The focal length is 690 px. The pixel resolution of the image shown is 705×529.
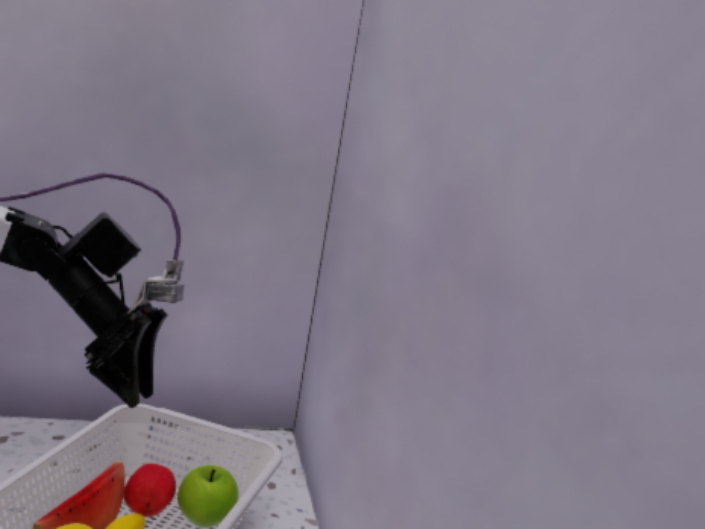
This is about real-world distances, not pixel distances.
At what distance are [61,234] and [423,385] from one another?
720 mm

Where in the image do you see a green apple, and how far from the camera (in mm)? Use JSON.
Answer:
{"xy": [206, 484], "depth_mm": 888}

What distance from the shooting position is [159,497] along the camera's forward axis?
88.6cm

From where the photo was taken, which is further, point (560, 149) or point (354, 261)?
point (354, 261)

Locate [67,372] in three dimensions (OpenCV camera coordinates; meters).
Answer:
(-0.495, 0.187, 1.171)

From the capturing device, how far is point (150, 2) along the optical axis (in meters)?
1.053

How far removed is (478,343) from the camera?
561 mm

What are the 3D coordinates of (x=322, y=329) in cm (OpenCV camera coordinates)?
(-5.2, 11.1, 116.9)

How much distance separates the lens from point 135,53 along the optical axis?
3.501 ft

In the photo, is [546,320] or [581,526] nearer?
[581,526]

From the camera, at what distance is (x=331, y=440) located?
3.331 feet

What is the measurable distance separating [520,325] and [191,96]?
0.774 metres

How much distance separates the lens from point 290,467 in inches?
43.88

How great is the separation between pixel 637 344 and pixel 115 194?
927 mm

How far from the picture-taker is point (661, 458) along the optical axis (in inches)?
13.50

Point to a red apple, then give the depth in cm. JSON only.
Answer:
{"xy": [140, 496], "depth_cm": 88.1}

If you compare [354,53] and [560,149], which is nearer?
[560,149]

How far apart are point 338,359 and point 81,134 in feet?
1.766

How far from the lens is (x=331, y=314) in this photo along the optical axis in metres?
1.113
